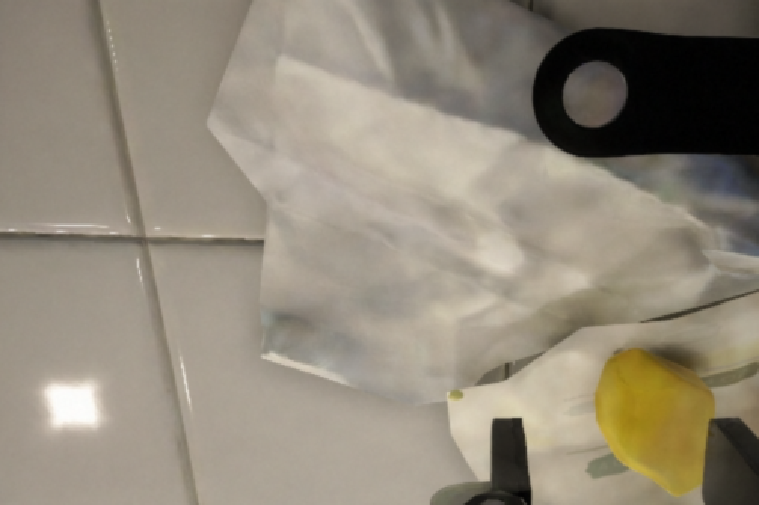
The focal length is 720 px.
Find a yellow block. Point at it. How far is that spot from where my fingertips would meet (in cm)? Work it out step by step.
Where the fingertips would meet: at (610, 453), depth ≈ 17.1 cm
Yellow block: at (646, 416), depth ≈ 21.0 cm
Ahead = object depth - fingertip depth = 21.0 - 17.1 = 3.9 cm
Right of the fingertips ≈ 1.8 cm
Down from the fingertips ≈ -0.5 cm
Total distance = √(ahead² + right² + down²) = √(3.9² + 1.8² + (-0.5)²) = 4.3 cm
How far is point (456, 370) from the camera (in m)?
0.232
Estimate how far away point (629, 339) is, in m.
0.214
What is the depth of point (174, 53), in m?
0.191
